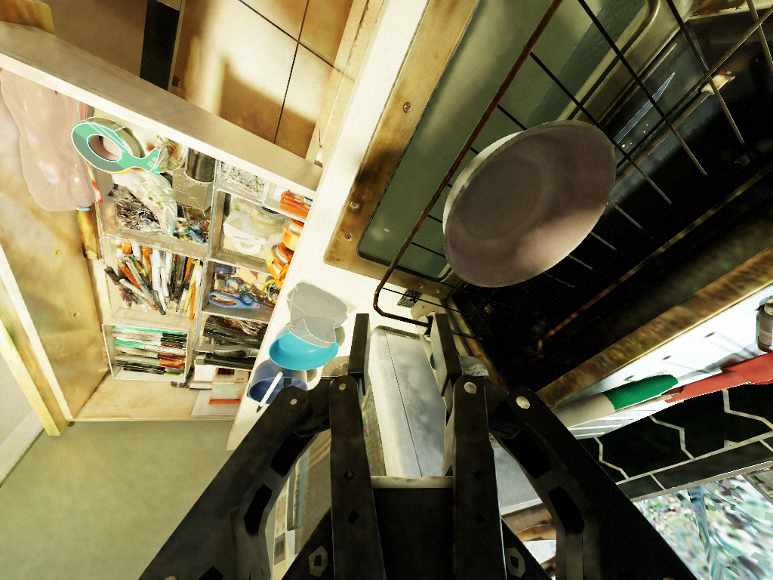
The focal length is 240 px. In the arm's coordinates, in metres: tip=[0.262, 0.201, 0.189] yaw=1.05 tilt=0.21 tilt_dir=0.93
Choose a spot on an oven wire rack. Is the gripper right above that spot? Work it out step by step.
Oven wire rack: pixel (485, 117)
Where the gripper would land: (363, 211)
Offset right in the image ≈ 0.076 m
Offset up in the image ≈ 0.086 m
Image right, in the arm's axes = (cos(yaw), sin(yaw)) = (cos(1.05), sin(1.05)) = (0.498, 0.867)
Image up, in the arm's axes = (-sin(yaw), cos(yaw)) = (-0.867, 0.498)
Move = offset right × image right + offset up × image up = 0.076 × (0.498, 0.867) + 0.086 × (-0.867, 0.498) = (-0.037, 0.109) m
Goal = tip + move = (0.262, 0.201) + (-0.037, 0.109) = (0.225, 0.310) m
Length of the move = √((-0.037)² + 0.109²) = 0.115 m
Lined up (within 0.02 m)? 0.115 ≥ 0.02, so no
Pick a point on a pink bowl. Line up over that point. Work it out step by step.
Pink bowl: pixel (518, 221)
Where the gripper would land: (363, 211)
Offset right in the image ≈ 0.126 m
Offset up in the image ≈ 0.013 m, ignoring height (the point only appears below the landing spot because of the viewpoint)
Image right, in the arm's axes = (cos(yaw), sin(yaw)) = (cos(1.05), sin(1.05)) = (0.498, 0.867)
Image up, in the arm's axes = (-sin(yaw), cos(yaw)) = (-0.867, 0.498)
Move = offset right × image right + offset up × image up = 0.126 × (0.498, 0.867) + 0.013 × (-0.867, 0.498) = (0.051, 0.116) m
Goal = tip + move = (0.262, 0.201) + (0.051, 0.116) = (0.313, 0.317) m
Length of the move = √(0.051² + 0.116²) = 0.127 m
Lined up before moving (within 0.02 m)? 0.127 ≥ 0.02, so no
